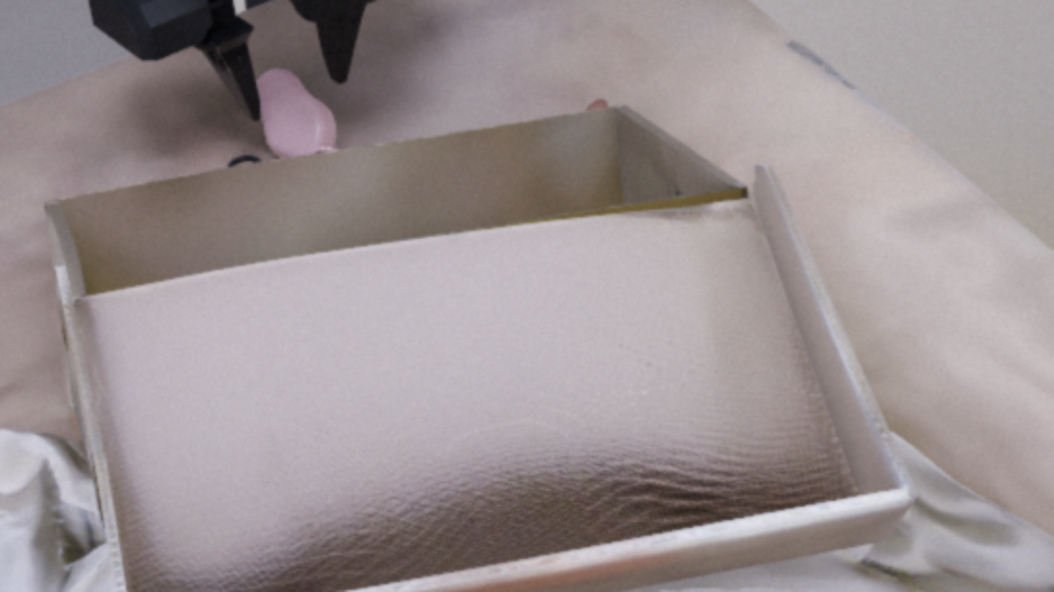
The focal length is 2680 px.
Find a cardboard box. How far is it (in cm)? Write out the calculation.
Location: (540, 301)
Endpoints: (83, 442), (834, 305)
Apparent span = sqrt((834 - 83)**2 + (442 - 305)**2) = 763 px
Actual span ~ 30.3 cm
Distance from the camera = focal length * actual span / apparent span = 2680 * 30.3 / 763 = 106.4 cm
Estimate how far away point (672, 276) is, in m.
1.109
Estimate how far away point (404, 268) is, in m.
1.103
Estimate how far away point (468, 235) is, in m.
1.115
